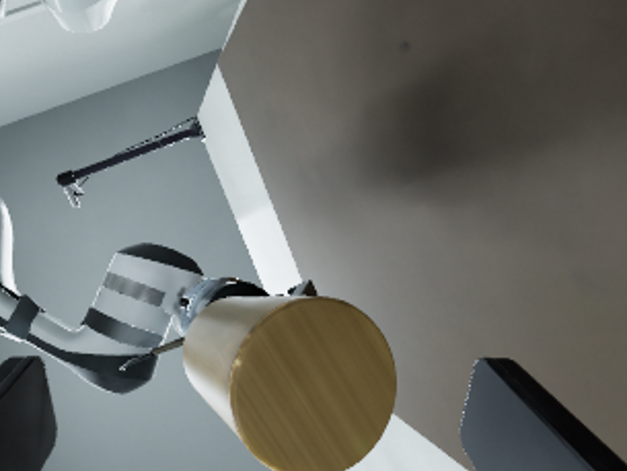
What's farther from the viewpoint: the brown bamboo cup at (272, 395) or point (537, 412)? The brown bamboo cup at (272, 395).
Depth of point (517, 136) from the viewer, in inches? About 15 in.
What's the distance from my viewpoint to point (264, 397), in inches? About 7 in.
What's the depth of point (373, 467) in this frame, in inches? About 46 in.
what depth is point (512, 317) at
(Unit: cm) About 47 cm.
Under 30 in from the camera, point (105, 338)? Yes.
